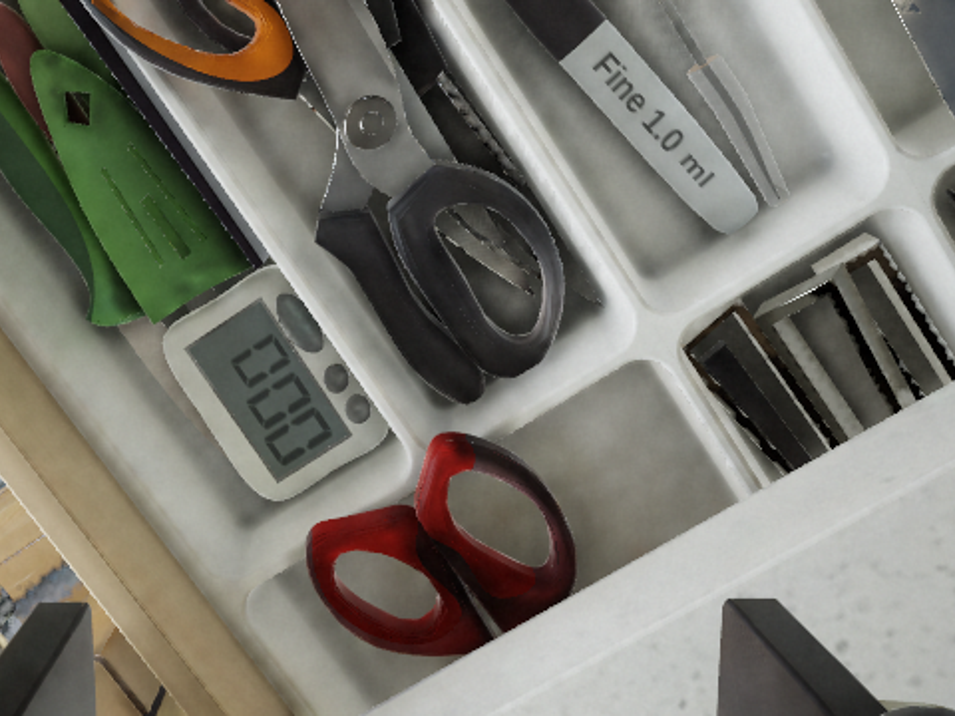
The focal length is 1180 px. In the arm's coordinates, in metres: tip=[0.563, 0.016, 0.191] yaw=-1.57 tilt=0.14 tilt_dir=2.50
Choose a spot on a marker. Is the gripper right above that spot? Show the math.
Marker: pixel (597, 42)
Spot straight below the gripper: (424, 279)
Error right in the image ≈ 0.057 m
Error up in the image ≈ 0.082 m
Image right, in the arm's axes = (cos(yaw), sin(yaw)) = (cos(-1.57), sin(-1.57)) = (0.001, -1.000)
Image up, in the arm's axes = (-sin(yaw), cos(yaw)) = (1.000, 0.001)
Move = error right × image right + error up × image up = 0.057 × (0.001, -1.000) + 0.082 × (1.000, 0.001) = (0.082, -0.057) m
Goal = tip + move = (0.563, 0.016) + (0.082, -0.057) = (0.645, -0.041) m
Distance to move = √(0.082² + (-0.057)²) = 0.100 m
Lined up (within 0.02 m)? 0.100 ≥ 0.02, so no
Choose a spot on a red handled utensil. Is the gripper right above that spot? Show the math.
Red handled utensil: pixel (452, 559)
Spot straight below the gripper: (424, 279)
Error right in the image ≈ 0.012 m
Error up in the image ≈ -0.098 m
Image right, in the arm's axes = (cos(yaw), sin(yaw)) = (cos(-1.57), sin(-1.57)) = (0.001, -1.000)
Image up, in the arm's axes = (-sin(yaw), cos(yaw)) = (1.000, 0.001)
Move = error right × image right + error up × image up = 0.012 × (0.001, -1.000) + (-0.098) × (1.000, 0.001) = (-0.098, -0.012) m
Goal = tip + move = (0.563, 0.016) + (-0.098, -0.012) = (0.465, 0.004) m
Distance to move = √((-0.098)² + (-0.012)²) = 0.099 m
Lined up (within 0.02 m)? 0.099 ≥ 0.02, so no
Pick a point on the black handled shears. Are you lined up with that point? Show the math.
Black handled shears: pixel (420, 191)
Spot straight below the gripper: (424, 279)
Error right in the image ≈ -0.002 m
Error up in the image ≈ 0.033 m
Image right, in the arm's axes = (cos(yaw), sin(yaw)) = (cos(-1.57), sin(-1.57)) = (0.001, -1.000)
Image up, in the arm's axes = (-sin(yaw), cos(yaw)) = (1.000, 0.001)
Move = error right × image right + error up × image up = -0.002 × (0.001, -1.000) + 0.033 × (1.000, 0.001) = (0.033, 0.002) m
Goal = tip + move = (0.563, 0.016) + (0.033, 0.002) = (0.596, 0.018) m
Distance to move = √(0.033² + 0.002²) = 0.033 m
Lined up (within 0.02 m)? 0.033 ≥ 0.02, so no
